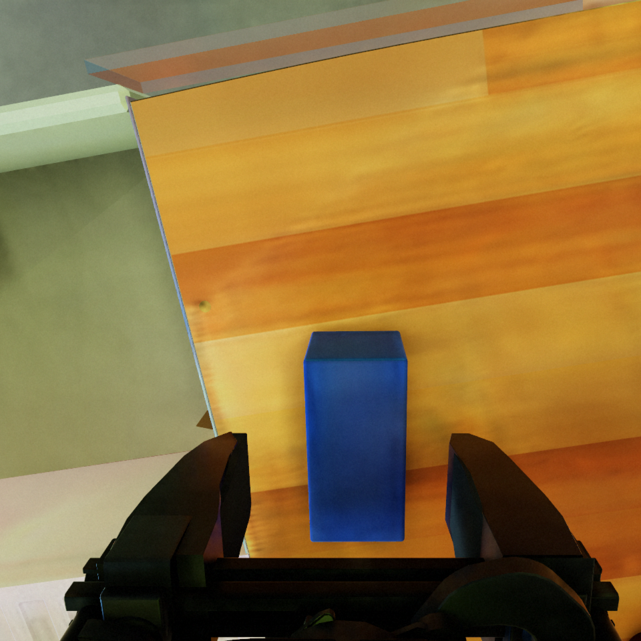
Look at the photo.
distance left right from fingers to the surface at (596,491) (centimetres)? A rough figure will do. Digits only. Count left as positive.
-9
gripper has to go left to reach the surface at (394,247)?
No
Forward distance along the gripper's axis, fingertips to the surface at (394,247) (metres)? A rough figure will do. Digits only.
0.04
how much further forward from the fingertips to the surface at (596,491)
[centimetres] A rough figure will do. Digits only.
4
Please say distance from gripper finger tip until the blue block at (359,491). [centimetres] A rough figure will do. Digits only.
2
